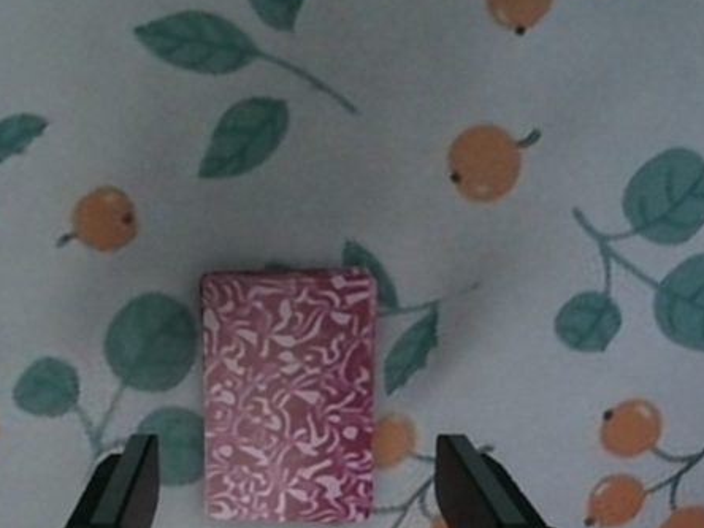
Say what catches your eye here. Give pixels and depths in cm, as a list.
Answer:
- pink patterned rectangle (292,394): 17.7 cm

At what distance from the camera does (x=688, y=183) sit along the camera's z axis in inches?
7.47

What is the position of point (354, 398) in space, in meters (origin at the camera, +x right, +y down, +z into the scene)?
(-0.001, 0.045, 0.181)

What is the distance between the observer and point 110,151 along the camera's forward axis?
0.152m

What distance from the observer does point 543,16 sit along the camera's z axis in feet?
0.552

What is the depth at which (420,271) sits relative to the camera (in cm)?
18.0

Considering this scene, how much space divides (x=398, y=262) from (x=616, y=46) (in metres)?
0.097

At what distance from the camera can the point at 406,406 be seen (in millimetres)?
190

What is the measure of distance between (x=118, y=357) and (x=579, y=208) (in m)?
0.163

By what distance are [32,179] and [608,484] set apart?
0.743ft

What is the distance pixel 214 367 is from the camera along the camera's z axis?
17.0 centimetres

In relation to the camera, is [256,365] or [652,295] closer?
[256,365]

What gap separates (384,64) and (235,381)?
11.5 centimetres

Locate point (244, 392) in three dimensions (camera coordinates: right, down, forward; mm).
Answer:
(-37, 43, 174)

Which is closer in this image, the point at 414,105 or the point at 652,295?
the point at 414,105

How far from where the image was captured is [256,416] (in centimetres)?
17.7

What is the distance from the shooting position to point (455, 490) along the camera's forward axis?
5.69 inches
